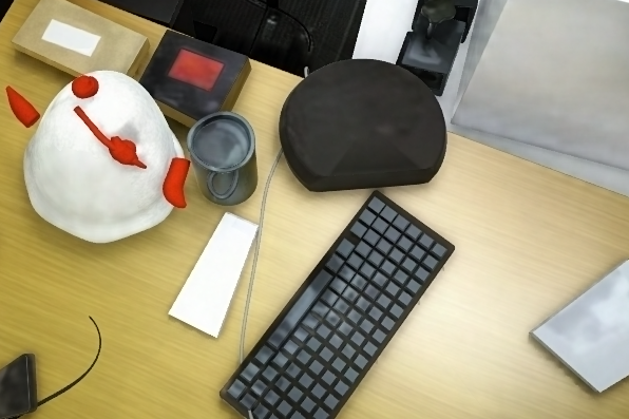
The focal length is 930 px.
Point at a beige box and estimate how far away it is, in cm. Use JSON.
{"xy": [93, 40], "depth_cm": 123.6}
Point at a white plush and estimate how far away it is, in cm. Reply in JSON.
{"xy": [126, 176], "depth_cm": 105.2}
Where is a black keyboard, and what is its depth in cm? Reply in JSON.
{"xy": [380, 256], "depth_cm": 115.8}
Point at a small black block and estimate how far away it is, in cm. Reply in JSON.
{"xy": [11, 397], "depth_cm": 109.5}
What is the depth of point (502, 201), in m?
1.213
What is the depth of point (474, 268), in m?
1.178
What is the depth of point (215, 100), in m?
1.193
